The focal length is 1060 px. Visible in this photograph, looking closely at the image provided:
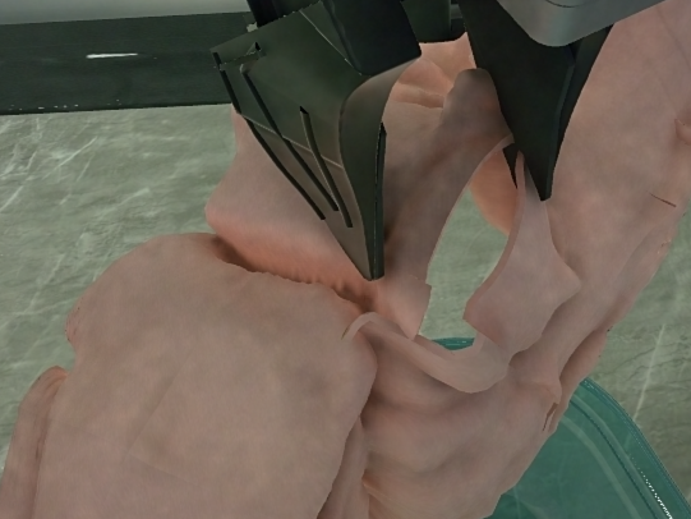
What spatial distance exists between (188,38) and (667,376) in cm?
46.8

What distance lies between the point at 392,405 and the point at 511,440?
0.051 meters

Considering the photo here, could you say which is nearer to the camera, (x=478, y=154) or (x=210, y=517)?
(x=210, y=517)

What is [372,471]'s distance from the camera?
384 millimetres

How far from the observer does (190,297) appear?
1.240ft

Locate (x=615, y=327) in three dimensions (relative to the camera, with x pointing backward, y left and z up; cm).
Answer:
(-58.8, -15.1, -3.8)

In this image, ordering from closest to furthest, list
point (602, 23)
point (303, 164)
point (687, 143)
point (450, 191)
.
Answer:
point (602, 23)
point (303, 164)
point (450, 191)
point (687, 143)

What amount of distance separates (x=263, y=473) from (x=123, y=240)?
1.226 feet

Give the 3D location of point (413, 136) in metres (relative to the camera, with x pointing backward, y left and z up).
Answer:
(-0.372, -0.024, 0.043)

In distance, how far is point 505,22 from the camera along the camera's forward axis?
34.6 cm

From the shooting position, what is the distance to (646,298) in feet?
1.974

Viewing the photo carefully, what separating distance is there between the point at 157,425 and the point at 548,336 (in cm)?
14.7

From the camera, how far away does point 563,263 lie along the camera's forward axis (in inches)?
14.99

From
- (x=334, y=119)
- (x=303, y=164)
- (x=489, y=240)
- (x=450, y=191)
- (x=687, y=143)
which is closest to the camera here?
(x=334, y=119)

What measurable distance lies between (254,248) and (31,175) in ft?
1.251

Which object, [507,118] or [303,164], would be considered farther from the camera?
[507,118]

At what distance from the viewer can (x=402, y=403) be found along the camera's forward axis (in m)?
0.366

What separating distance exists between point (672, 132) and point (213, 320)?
0.188 m

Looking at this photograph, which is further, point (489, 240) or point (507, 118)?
point (489, 240)

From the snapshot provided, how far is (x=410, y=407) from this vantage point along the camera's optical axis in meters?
0.366

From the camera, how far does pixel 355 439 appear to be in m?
0.359

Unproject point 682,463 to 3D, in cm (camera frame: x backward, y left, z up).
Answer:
(-52.1, -16.8, -10.2)

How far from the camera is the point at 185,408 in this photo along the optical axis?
1.151ft
